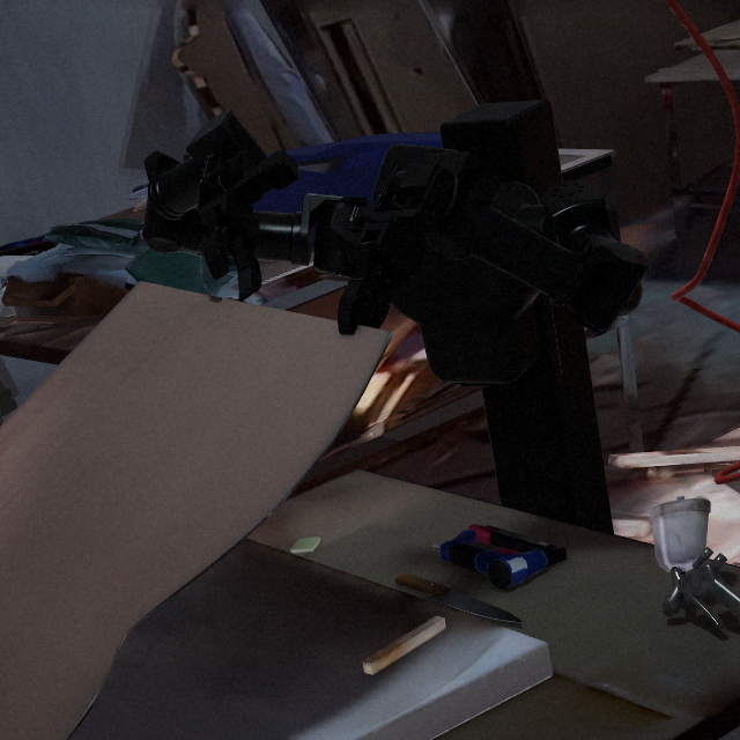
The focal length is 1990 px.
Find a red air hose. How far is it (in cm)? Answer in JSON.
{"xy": [726, 322], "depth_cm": 210.5}
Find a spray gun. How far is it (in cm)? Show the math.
Pixel: (686, 548)
Edges: (689, 511), (702, 611)
Apparent size = sqrt((702 - 689)^2 + (611 - 511)^2) = 101 px
Physical size: about 15.3 cm
Depth = focal length * physical size / apparent size = 1990 * 15.3 / 101 = 301.5 cm
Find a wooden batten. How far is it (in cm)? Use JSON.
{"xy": [415, 641], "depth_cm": 282.6}
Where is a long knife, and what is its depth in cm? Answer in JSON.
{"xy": [446, 596], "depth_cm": 309.2}
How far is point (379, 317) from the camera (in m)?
2.74
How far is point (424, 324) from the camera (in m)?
3.38
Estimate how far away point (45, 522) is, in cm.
279.0
